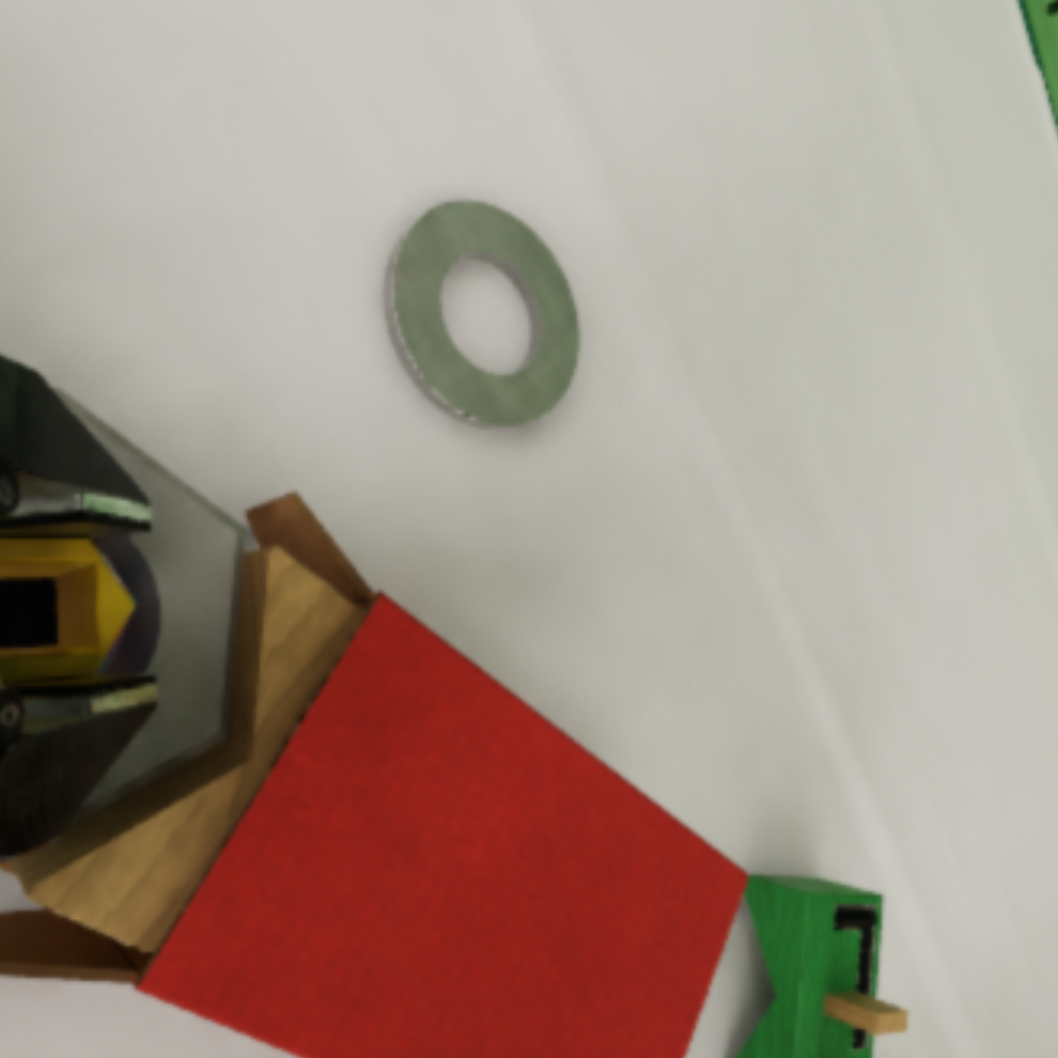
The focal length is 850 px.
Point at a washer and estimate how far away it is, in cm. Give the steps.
Location: (418, 357)
Endpoints: (429, 211), (533, 419)
Size in the image = sqrt((533 - 429)^2 + (419 - 211)^2) = 233 px
Actual size: about 8.0 cm
Distance from the camera = focal length * actual size / size in the image = 850 * 8.0 / 233 = 29.2 cm
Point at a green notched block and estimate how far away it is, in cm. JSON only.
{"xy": [790, 915], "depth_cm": 35.2}
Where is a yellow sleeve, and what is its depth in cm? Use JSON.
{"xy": [97, 588], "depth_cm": 15.0}
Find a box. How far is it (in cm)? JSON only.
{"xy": [482, 851], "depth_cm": 21.8}
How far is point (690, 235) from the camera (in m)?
0.384
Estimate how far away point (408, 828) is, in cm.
20.6
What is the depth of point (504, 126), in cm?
32.4
